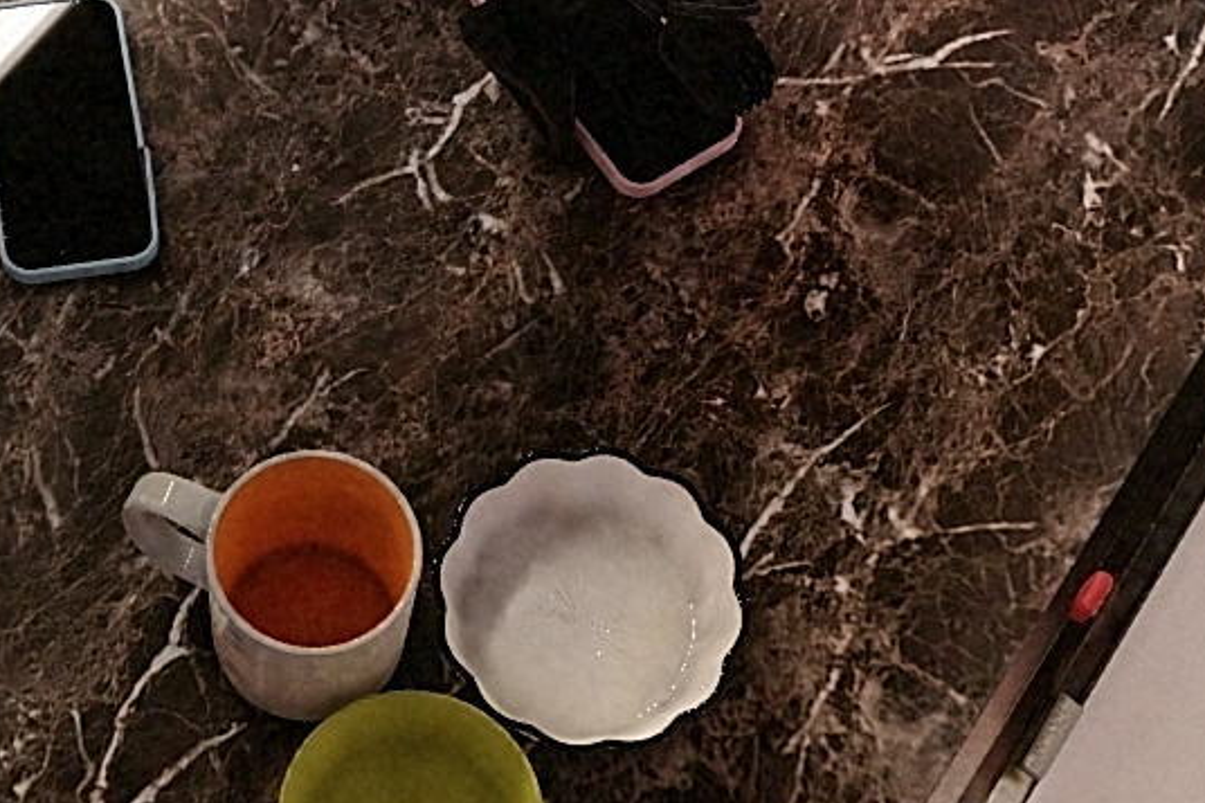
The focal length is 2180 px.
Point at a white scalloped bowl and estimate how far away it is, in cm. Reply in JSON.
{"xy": [603, 626], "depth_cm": 99.9}
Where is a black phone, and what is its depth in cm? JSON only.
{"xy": [30, 91], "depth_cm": 107.5}
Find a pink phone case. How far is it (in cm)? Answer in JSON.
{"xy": [605, 163], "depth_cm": 107.9}
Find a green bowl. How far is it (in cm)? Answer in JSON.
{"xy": [408, 777], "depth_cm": 96.5}
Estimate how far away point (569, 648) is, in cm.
99.4
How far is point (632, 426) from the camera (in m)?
1.043
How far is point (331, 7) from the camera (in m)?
1.117
